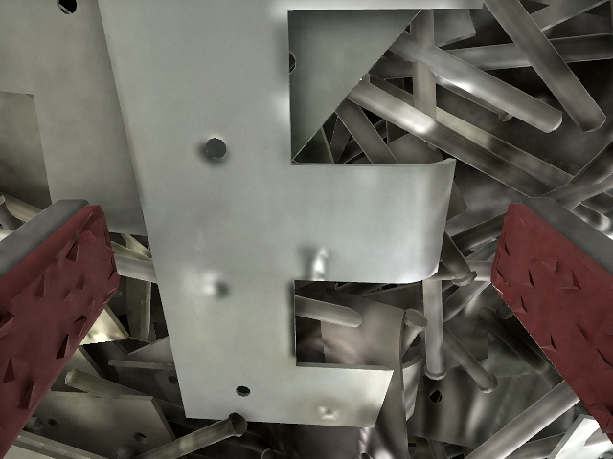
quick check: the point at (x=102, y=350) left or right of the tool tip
left
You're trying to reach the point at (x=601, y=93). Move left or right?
right
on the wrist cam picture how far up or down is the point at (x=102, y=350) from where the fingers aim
0.041 meters down
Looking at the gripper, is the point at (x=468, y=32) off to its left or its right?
right
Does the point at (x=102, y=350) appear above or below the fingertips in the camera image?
below
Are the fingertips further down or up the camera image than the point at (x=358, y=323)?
up
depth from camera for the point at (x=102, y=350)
0.108 meters
